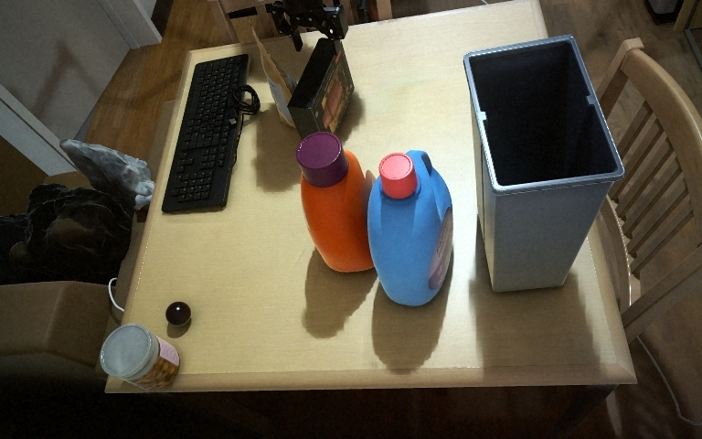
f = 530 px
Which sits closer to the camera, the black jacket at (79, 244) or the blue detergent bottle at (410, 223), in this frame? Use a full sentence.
For the black jacket at (79, 244) versus the blue detergent bottle at (410, 223), closer to the camera is the blue detergent bottle.
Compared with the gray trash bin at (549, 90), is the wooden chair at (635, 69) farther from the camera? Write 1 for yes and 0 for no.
1
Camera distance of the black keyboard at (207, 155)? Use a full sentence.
The black keyboard at (207, 155) has a depth from the camera of 1.182 m.
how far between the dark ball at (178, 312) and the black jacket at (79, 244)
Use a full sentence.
The vector from the dark ball at (178, 312) to the black jacket at (79, 244) has a length of 0.343 m.
